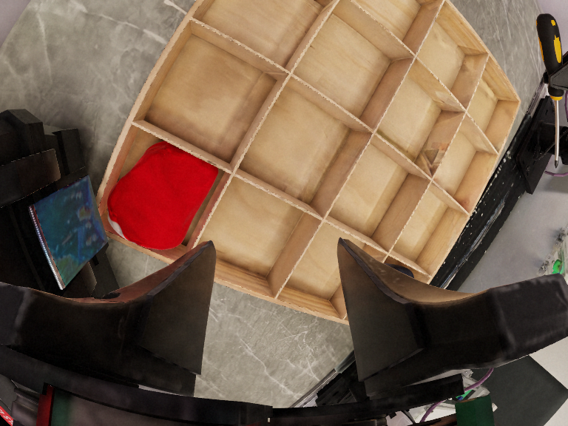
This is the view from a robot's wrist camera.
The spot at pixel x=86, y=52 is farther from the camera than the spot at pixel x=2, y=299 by 0.20 m.
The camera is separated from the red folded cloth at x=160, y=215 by 0.26 m.
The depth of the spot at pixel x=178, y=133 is 0.28 m.
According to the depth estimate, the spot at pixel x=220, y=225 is 0.33 m from the camera.
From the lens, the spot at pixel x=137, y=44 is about 0.24 m away.
